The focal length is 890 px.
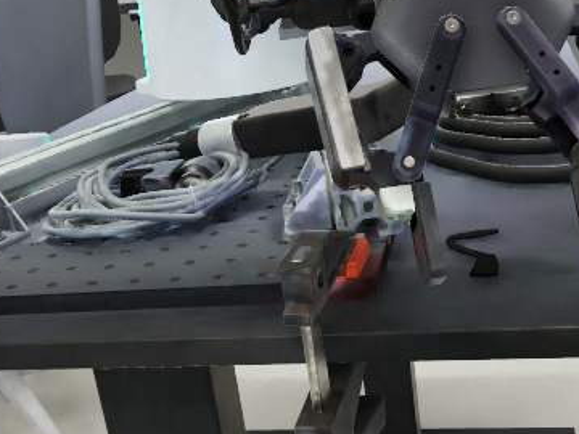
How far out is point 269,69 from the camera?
69.6 centimetres

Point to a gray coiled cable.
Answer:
[95, 195]

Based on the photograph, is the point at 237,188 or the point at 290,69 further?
the point at 290,69

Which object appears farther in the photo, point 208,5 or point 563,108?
point 208,5

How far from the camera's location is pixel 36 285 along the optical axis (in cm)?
52.7

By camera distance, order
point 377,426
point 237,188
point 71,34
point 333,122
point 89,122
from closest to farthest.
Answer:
1. point 333,122
2. point 377,426
3. point 237,188
4. point 89,122
5. point 71,34

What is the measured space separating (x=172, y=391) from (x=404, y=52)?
0.989 feet

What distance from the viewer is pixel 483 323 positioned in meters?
0.424

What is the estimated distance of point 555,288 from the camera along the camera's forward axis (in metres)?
0.451

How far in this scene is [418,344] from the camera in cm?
42.8

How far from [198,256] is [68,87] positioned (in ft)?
4.077

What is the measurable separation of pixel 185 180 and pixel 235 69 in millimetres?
126

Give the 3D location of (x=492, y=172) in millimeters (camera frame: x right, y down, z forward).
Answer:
(146, -32, 629)

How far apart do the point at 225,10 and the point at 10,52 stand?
1.552 meters

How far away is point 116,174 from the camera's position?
0.649 m

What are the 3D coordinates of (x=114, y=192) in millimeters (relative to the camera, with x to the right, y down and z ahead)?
(-129, -18, 664)

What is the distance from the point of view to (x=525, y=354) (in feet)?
1.371

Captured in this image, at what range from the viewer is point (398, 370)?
144.3cm
